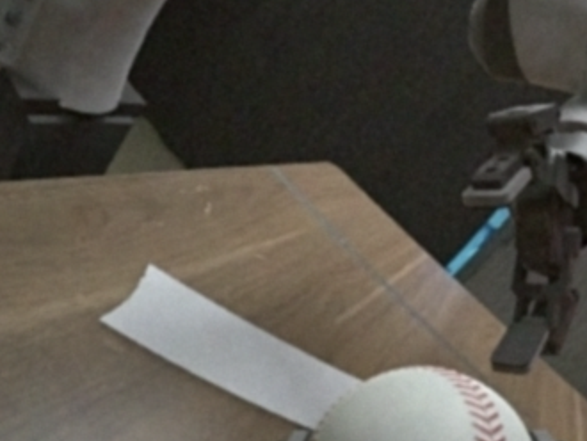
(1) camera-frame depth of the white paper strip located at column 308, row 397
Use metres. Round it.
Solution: 0.39
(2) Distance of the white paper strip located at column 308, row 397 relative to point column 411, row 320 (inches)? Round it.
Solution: 10
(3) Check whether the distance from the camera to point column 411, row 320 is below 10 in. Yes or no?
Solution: No
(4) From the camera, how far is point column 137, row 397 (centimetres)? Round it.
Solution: 30
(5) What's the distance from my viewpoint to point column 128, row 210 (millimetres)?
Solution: 431
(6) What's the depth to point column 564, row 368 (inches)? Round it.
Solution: 72
